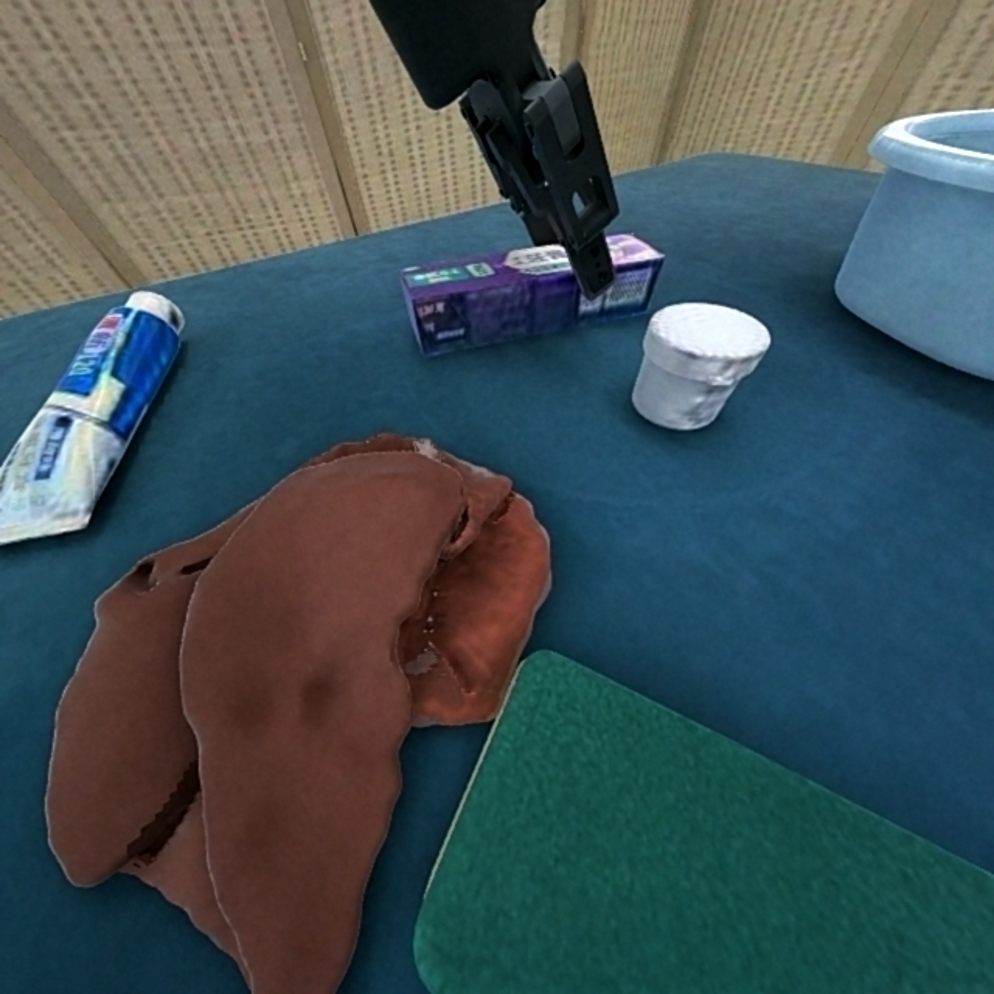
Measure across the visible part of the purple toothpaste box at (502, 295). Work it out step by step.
True size ≈ 18.6 cm
Edges: (408, 313), (661, 267)
Apparent size = √((661 − 408)² + (313 − 267)²) = 257 px
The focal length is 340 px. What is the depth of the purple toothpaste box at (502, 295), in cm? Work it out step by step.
Depth = focal length × true size ÷ apparent size = 340 × 18.6 ÷ 257 = 24.6 cm
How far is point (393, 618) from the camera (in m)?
0.10
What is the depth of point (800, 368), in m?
0.22
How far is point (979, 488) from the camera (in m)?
0.16
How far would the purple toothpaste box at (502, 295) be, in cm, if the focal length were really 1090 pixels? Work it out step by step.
Depth = focal length × true size ÷ apparent size = 1090 × 18.6 ÷ 257 = 78.9 cm
